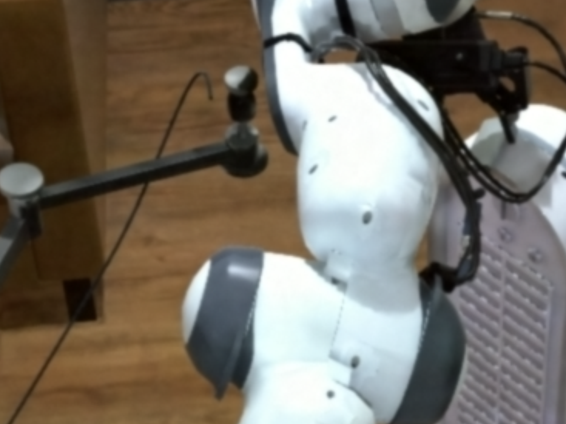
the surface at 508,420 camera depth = 239 centimetres.
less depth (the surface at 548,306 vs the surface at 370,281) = The surface at 370,281.
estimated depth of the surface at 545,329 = 222 centimetres.
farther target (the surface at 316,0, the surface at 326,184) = The surface at 316,0.
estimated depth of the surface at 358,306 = 159 centimetres.
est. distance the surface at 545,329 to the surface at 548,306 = 4 centimetres.
